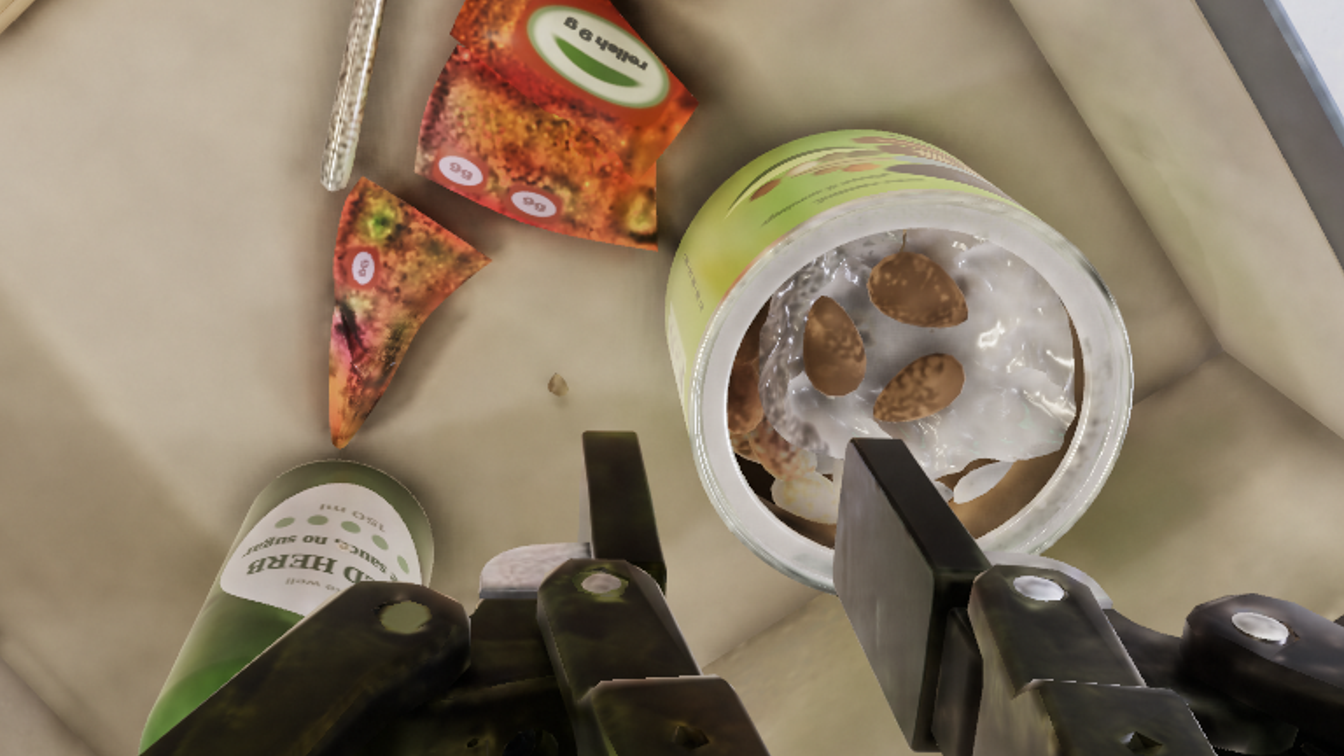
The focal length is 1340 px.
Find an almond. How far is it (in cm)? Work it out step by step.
Position in the image: (826, 347)
Opposite edges: (834, 301), (834, 397)
Apparent size = 397 - 301 = 96 px
Physical size ≈ 2.1 cm
Depth = focal length × physical size / apparent size = 1340 × 2.1 / 96 = 29.3 cm
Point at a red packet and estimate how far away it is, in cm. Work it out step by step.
Position in the image: (578, 179)
Opposite edges: (427, 103), (655, 218)
Apparent size = √((655 - 427)² + (218 - 103)²) = 255 px
Physical size ≈ 5.8 cm
Depth = focal length × physical size / apparent size = 1340 × 5.8 / 255 = 30.5 cm
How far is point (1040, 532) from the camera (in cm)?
27.2
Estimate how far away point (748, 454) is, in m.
0.297
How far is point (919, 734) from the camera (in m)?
0.141
